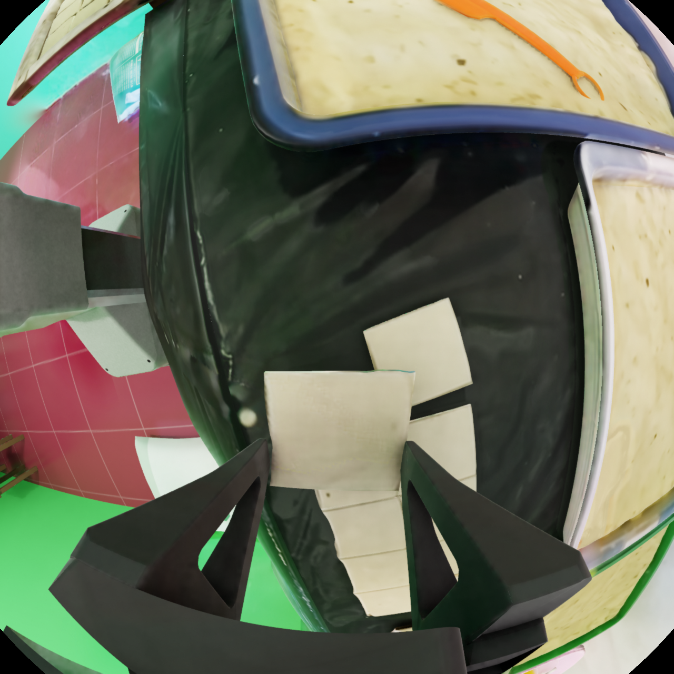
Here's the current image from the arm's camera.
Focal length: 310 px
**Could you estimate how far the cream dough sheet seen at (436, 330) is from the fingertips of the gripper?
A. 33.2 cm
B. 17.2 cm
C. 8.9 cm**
C. 8.9 cm

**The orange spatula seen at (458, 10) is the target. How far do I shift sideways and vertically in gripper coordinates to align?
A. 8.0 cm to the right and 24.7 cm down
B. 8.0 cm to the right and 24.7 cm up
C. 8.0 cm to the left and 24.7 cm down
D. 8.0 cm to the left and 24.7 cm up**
B. 8.0 cm to the right and 24.7 cm up

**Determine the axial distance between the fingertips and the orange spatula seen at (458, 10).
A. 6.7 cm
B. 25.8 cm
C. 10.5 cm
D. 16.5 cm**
C. 10.5 cm

